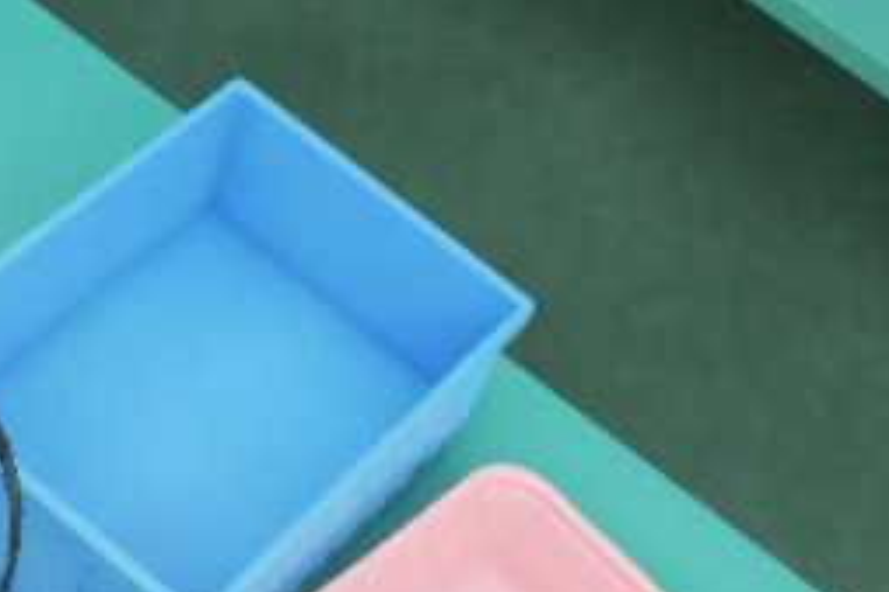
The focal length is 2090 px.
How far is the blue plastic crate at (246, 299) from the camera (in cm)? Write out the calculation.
Real size ≈ 27.3 cm
Opposite edges: (43, 220), (353, 534)
Apparent size = sqrt((353 - 43)^2 + (534 - 220)^2) = 441 px
Distance = focal length * real size / apparent size = 2090 * 27.3 / 441 = 129.4 cm
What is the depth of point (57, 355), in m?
1.362
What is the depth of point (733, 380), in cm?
244.1
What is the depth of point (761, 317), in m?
2.507
